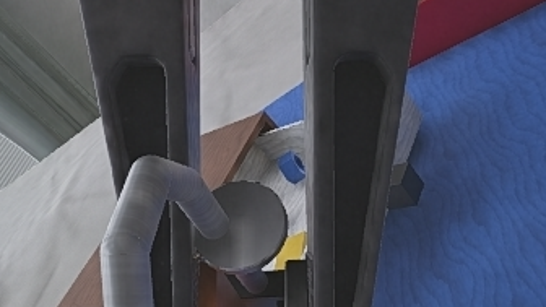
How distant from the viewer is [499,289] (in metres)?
0.259

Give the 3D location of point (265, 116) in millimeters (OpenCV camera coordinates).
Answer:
(-6, -27, 450)

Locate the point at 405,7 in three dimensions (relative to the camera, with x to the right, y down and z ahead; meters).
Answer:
(0.019, -0.020, 0.085)

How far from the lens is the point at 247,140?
1.413 ft

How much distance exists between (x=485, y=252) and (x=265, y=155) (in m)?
0.225

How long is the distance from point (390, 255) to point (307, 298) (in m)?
0.240

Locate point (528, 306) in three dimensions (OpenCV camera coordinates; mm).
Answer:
(110, 66, 243)

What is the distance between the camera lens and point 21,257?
88.2 cm

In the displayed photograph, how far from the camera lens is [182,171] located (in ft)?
0.234

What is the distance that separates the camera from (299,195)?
40.3cm

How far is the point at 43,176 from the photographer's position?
1268 millimetres

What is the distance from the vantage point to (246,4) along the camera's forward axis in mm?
1167

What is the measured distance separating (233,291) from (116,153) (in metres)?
0.037

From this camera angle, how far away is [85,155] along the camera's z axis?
114.0cm

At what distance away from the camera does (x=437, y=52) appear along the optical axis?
1.480ft
